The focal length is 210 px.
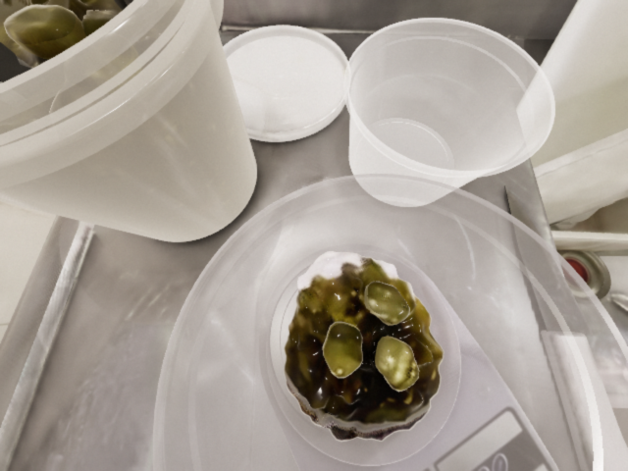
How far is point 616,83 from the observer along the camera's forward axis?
0.874 feet

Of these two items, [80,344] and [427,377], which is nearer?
[427,377]

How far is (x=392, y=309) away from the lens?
0.423ft

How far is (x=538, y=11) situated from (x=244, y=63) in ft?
1.296

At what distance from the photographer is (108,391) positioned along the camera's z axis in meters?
0.187

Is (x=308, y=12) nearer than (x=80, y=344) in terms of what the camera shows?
No

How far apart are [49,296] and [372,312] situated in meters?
0.297

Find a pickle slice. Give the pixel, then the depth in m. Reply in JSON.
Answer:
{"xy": [381, 296], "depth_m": 0.131}

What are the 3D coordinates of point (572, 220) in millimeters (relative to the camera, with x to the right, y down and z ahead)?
(491, -29, 401)

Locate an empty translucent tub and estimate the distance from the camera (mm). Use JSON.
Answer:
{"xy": [459, 97], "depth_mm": 223}

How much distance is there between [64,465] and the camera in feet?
0.565

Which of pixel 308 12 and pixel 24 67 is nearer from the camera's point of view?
pixel 24 67

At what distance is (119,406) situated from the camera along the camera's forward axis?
7.22 inches

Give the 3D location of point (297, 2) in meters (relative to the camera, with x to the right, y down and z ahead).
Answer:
(-0.022, -0.313, 0.284)

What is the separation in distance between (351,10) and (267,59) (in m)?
0.133

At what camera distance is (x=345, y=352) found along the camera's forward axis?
0.120 metres

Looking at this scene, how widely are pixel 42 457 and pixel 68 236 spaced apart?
0.189 metres

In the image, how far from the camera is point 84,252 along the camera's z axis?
22.4 cm

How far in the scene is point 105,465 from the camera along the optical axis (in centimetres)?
17.2
